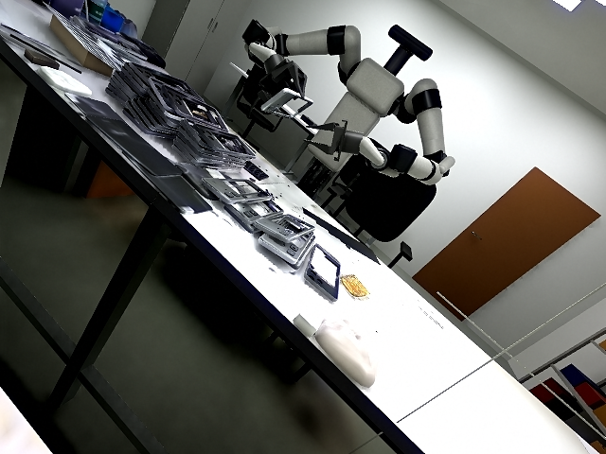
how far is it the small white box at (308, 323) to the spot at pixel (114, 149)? Best guess: 435 millimetres.
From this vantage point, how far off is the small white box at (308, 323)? I'd estimate 405 millimetres.
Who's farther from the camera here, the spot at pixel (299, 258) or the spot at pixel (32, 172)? the spot at pixel (32, 172)
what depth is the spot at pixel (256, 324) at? It's 1413 millimetres away.
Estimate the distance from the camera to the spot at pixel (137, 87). Around 594 millimetres.
